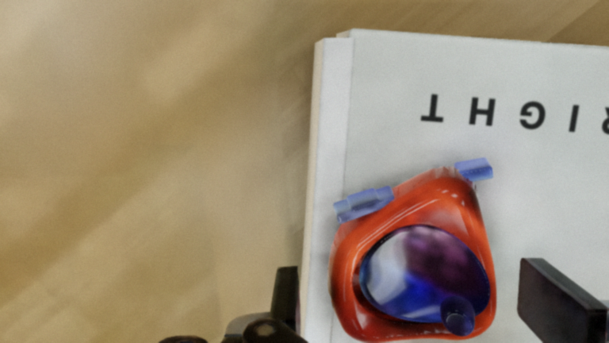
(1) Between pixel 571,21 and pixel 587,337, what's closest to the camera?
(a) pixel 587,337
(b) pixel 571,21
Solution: (a)
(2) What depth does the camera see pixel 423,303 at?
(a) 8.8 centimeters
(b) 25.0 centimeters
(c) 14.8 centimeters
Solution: (c)
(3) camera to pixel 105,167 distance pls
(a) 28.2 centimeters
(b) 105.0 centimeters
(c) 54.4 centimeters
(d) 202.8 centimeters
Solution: (a)
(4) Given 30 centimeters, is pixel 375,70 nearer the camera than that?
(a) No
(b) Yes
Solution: (b)
